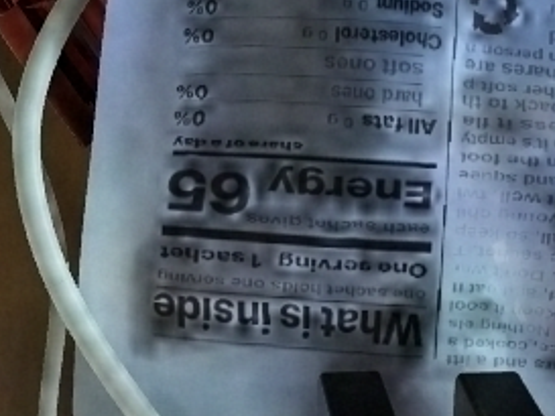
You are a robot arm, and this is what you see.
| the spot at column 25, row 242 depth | 0.28 m |
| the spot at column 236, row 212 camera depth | 0.18 m |
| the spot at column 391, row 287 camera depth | 0.17 m |
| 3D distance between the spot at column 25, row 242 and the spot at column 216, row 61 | 0.12 m |
